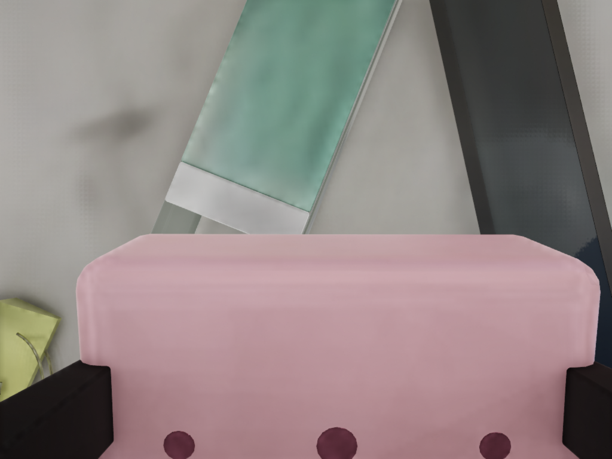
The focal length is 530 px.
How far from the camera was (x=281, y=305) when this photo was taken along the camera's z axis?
61mm

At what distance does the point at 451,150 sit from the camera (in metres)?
0.198

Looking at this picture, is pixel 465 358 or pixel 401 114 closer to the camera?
pixel 465 358

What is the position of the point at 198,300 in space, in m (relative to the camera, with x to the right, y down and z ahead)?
(-0.012, 0.008, 0.061)

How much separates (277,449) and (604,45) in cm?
20.2

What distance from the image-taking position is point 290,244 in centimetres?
7.2

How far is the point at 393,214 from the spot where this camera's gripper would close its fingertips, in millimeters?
121

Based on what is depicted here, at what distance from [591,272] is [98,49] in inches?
7.62

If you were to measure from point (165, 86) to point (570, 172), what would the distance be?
156 mm

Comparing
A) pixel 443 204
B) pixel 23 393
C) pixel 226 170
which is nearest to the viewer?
pixel 23 393

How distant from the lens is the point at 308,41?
0.150m

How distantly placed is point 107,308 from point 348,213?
14.2 centimetres

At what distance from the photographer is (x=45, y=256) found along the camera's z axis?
0.649 ft

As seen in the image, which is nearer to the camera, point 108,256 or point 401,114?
point 108,256

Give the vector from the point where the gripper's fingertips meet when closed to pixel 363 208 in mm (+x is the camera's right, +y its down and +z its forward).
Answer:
(18, -29, 115)

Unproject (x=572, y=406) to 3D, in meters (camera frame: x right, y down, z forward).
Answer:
(0.031, 0.020, 0.061)

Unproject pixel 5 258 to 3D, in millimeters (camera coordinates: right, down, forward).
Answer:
(-113, 11, 198)

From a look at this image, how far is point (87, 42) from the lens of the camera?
0.660ft

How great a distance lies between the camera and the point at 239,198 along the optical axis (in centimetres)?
14.8

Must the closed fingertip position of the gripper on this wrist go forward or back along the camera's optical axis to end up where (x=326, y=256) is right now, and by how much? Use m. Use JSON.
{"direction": "back", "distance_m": 0.019}

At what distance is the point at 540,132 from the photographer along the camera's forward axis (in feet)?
0.650

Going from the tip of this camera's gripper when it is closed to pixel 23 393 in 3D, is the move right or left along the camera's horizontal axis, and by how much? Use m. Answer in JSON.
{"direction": "left", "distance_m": 0.032}

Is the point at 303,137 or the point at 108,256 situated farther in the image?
the point at 303,137

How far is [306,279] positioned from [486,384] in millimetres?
25

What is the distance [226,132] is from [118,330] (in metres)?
0.096

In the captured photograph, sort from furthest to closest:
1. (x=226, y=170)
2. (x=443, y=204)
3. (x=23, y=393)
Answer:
(x=443, y=204)
(x=226, y=170)
(x=23, y=393)

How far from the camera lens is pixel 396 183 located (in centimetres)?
19.7
